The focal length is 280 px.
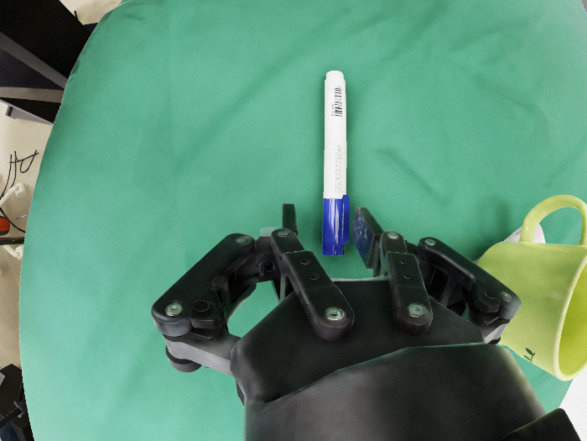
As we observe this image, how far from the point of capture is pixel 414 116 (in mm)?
191

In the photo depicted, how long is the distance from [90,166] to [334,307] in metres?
0.216

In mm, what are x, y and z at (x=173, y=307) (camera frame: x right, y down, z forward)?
(-36, 26, 76)

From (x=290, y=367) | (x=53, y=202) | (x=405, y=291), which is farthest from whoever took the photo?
(x=53, y=202)

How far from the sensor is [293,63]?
7.41 inches

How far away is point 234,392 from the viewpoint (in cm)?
18.5

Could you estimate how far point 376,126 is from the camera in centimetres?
19.1

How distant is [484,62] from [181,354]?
1.065 ft

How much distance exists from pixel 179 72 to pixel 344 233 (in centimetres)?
17.5

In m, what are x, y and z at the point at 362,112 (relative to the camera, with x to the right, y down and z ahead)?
(0.051, -0.079, 0.190)

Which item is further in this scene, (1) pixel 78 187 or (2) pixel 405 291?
(1) pixel 78 187

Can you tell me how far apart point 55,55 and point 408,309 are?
1.446ft

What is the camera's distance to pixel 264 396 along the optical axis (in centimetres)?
5.5

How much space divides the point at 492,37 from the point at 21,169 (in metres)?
1.663

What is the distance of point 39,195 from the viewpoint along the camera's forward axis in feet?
0.592

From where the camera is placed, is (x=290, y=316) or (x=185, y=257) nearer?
(x=290, y=316)

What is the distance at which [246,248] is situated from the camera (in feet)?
0.370

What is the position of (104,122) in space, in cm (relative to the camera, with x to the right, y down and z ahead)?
(-15.6, -8.2, 18.4)

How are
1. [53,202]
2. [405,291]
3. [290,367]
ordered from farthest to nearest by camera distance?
[53,202] → [405,291] → [290,367]

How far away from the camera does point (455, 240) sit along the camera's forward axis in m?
0.196

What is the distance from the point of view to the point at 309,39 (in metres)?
0.192

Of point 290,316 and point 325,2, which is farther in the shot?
point 325,2

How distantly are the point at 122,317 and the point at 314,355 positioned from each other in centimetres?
18.6
